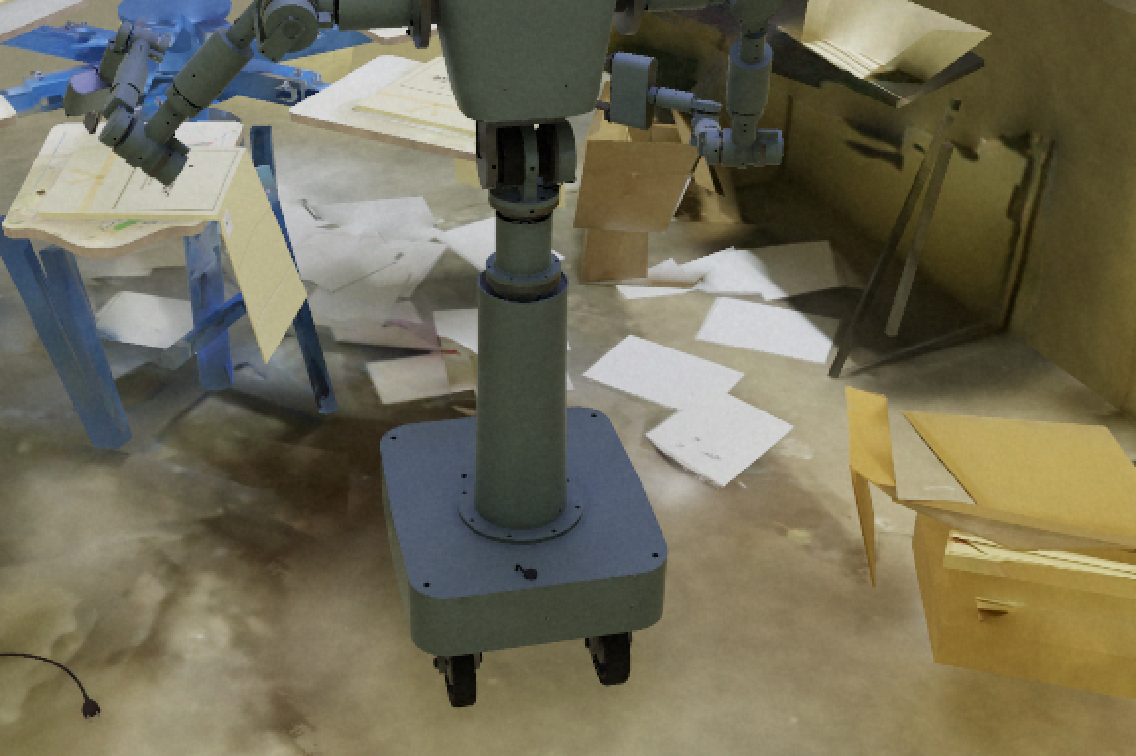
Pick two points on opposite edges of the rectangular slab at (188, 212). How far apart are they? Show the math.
True size ≈ 52.3 cm
Opposite edges: (85, 145), (304, 288)
Size in the image = √((304 − 85)² + (288 − 145)²) = 262 px
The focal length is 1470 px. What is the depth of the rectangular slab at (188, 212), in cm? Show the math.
Depth = focal length × true size / size in the image = 1470 × 52.3 / 262 = 293.4 cm
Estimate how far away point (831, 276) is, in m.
4.404
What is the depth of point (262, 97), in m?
3.353
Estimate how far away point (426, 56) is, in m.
4.108
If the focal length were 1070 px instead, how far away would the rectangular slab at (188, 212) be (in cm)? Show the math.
Depth = focal length × true size / size in the image = 1070 × 52.3 / 262 = 213.6 cm
